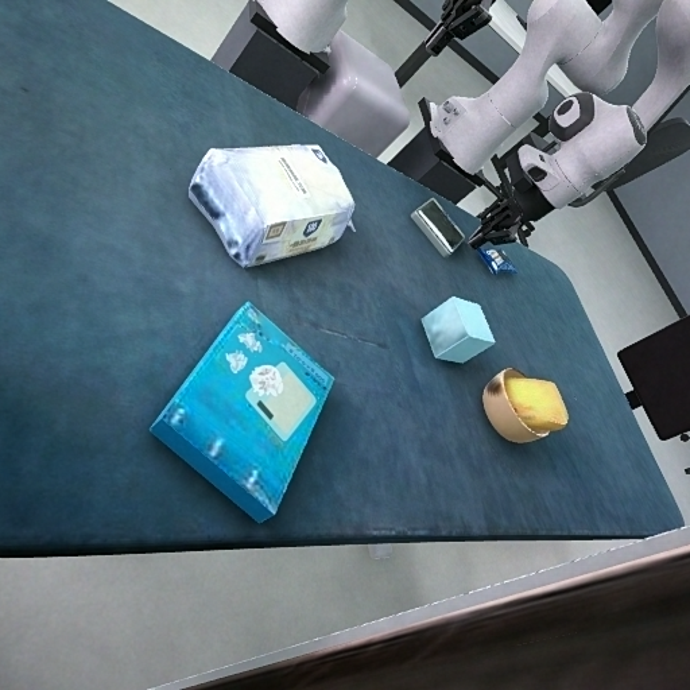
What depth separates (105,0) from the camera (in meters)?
0.768

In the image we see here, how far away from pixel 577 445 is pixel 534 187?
472mm

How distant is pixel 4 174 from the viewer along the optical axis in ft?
1.725

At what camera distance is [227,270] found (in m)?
0.660

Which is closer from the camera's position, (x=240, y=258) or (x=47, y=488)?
(x=47, y=488)

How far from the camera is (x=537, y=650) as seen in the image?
372 millimetres

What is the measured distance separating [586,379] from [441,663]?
0.950 m

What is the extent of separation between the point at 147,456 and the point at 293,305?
28.7 cm

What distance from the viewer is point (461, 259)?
1.123m

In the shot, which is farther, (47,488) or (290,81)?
(290,81)

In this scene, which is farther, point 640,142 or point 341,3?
point 341,3

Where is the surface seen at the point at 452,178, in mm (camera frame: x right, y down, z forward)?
(258, -400, 1380)

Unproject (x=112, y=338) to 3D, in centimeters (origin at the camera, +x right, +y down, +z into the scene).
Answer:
(-20.9, -0.5, 51.4)

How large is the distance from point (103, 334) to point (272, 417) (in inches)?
6.78

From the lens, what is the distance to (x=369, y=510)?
62.0 centimetres

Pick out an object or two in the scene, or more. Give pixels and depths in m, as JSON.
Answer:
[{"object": "beige bowl", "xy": [507, 426], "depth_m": 0.853}, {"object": "teal blue box", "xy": [274, 384], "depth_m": 0.582}, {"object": "light blue cube block", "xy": [465, 334], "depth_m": 0.833}]

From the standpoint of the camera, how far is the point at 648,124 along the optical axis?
3.381ft

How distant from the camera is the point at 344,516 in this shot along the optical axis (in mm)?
591
